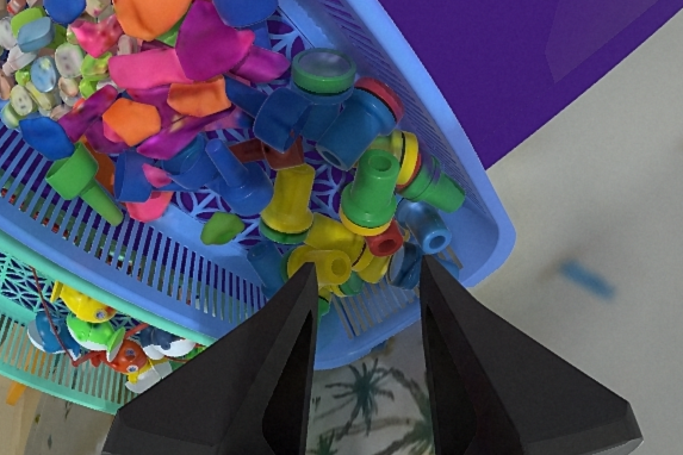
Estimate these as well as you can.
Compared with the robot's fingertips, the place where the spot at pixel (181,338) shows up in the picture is lower.
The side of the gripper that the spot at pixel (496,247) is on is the right.
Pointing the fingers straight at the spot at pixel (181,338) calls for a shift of 4.1 inches to the left and 3.3 inches down.
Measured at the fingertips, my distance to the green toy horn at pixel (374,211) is 1.4 inches.
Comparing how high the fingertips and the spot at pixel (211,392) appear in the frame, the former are higher.
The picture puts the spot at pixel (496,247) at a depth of 6.6 inches.
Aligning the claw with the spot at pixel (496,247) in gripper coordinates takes 2.4 inches to the right and 1.1 inches down.
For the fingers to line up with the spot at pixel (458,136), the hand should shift 1.2 inches to the right.
